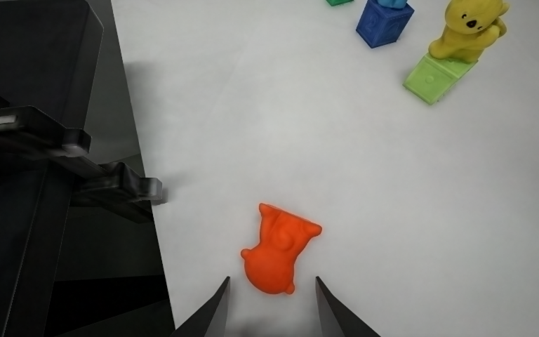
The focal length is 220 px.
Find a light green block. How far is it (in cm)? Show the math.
Location: (436, 78)
Edge pixels: (424, 55), (452, 85)
Span in the image = √((452 - 424)² + (85 - 55)²) = 41 px
Actual span ≈ 5.5 cm
Depth = focal length · actual span / span in the image = 220 · 5.5 / 41 = 29.5 cm
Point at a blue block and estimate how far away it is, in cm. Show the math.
Location: (387, 28)
Edge pixels: (363, 10), (401, 33)
Span in the image = √((401 - 363)² + (33 - 10)²) = 44 px
Actual span ≈ 7.6 cm
Depth = focal length · actual span / span in the image = 220 · 7.6 / 44 = 38.0 cm
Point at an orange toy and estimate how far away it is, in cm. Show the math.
Location: (260, 267)
Edge pixels: (260, 290), (292, 214)
Span in the image = √((292 - 260)² + (290 - 214)²) = 82 px
Actual span ≈ 7.5 cm
Depth = focal length · actual span / span in the image = 220 · 7.5 / 82 = 20.1 cm
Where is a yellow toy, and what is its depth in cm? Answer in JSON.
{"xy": [464, 43], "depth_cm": 27.2}
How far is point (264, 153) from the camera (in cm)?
28.8
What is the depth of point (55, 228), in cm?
15.7
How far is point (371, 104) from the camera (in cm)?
33.0
